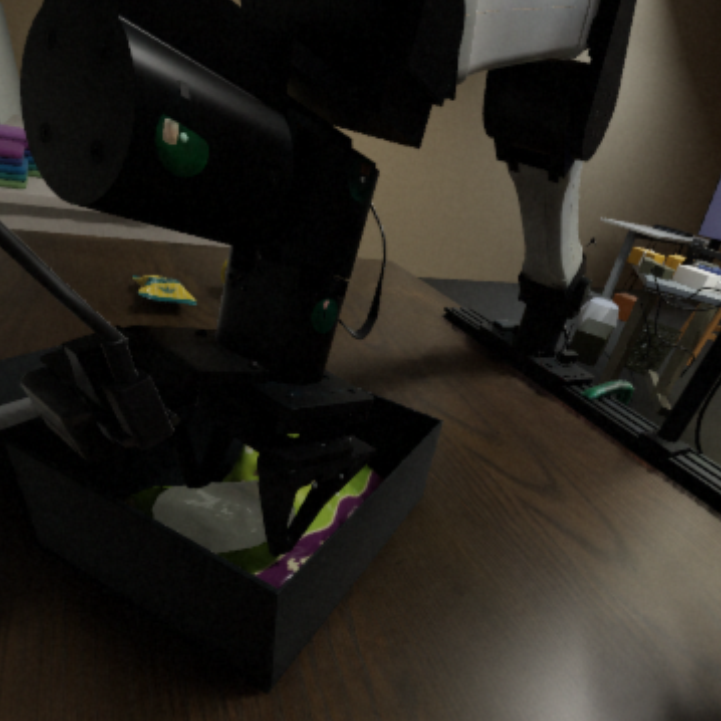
Prompt: I want the one farther from the camera, the spot at pixel (687,629) or the spot at pixel (523,693).
Response: The spot at pixel (687,629)

Prompt: Tell me the distance between the spot at pixel (523,693) and the spot at pixel (35,497). In centimetres, please.
Response: 30.1 cm

Prompt: In this picture, how far from the camera is the spot at pixel (593,611)? In centimetres, please.
Response: 27.8 cm

Prompt: For the spot at pixel (85,215) and the spot at pixel (356,557), whose distance to the camera is larger?
Response: The spot at pixel (85,215)

Prompt: Estimate the real-world distance between the spot at pixel (260,661) and the spot at pixel (593,611). In centimetres, please.
Response: 23.0 cm

Prompt: Distance from camera to the spot at pixel (35,497): does it exceed 50 cm? True or false?
Response: False

